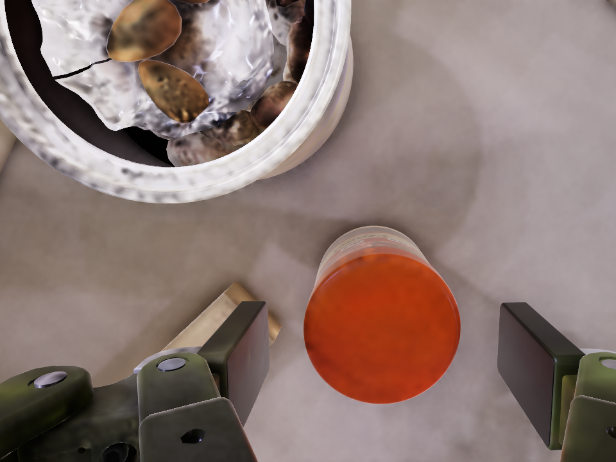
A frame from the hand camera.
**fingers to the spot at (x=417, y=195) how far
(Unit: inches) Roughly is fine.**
2 inches

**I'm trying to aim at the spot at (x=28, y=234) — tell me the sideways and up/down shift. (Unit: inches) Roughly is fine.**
left by 5 inches, then up by 1 inch

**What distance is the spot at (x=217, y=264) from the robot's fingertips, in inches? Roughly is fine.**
3 inches

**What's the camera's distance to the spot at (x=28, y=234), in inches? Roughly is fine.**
7 inches

